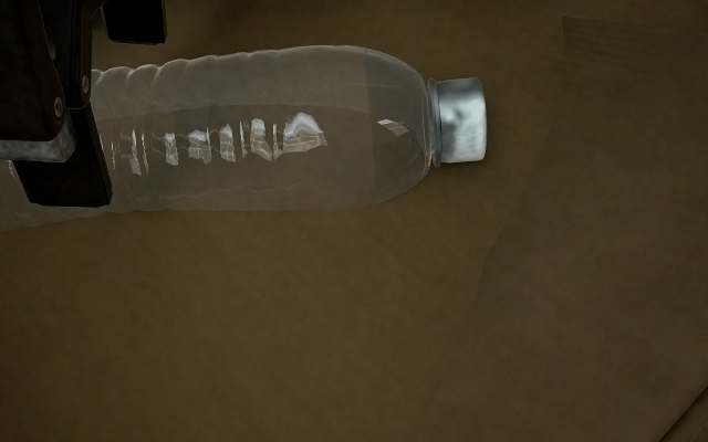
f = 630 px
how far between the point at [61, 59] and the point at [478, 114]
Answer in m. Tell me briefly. They're about 0.129 m apart.
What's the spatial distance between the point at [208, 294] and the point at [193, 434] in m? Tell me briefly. Somewhere around 0.043 m.
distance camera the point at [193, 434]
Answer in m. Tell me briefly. Estimated at 0.172 m.
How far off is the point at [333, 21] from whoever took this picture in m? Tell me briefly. 0.309 m, roughly.
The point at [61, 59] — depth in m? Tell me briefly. About 0.146 m from the camera.
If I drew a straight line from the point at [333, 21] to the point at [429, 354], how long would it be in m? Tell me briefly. roughly 0.184 m
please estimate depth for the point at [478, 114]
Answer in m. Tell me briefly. Estimated at 0.213 m.
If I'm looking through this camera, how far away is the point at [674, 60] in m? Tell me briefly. Around 0.279 m.
